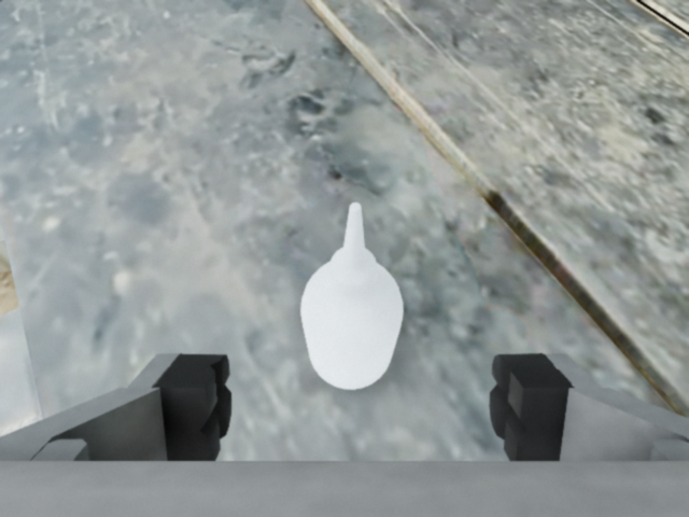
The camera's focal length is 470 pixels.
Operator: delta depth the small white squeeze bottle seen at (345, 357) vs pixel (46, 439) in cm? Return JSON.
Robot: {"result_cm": 6.5}
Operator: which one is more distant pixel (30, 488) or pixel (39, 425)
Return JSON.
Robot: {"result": "pixel (39, 425)"}
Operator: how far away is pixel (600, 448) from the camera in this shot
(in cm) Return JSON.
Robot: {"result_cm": 8.1}
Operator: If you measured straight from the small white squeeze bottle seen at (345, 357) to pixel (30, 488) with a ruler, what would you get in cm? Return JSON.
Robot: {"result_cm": 9.1}
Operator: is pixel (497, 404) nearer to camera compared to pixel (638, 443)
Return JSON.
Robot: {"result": false}
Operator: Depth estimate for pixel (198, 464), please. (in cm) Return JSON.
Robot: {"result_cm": 5.3}
